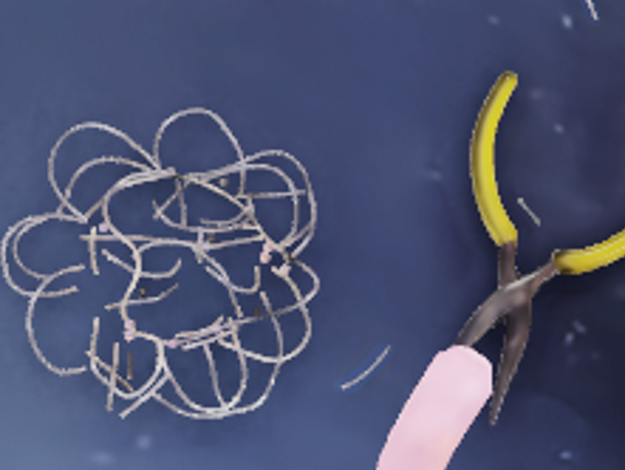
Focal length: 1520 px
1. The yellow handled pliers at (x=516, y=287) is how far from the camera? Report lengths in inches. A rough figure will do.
21
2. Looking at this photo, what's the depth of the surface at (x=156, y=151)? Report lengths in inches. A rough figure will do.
22
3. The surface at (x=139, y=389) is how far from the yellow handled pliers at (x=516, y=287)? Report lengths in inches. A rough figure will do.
5
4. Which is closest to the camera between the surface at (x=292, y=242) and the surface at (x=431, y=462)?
surface at (x=431, y=462)
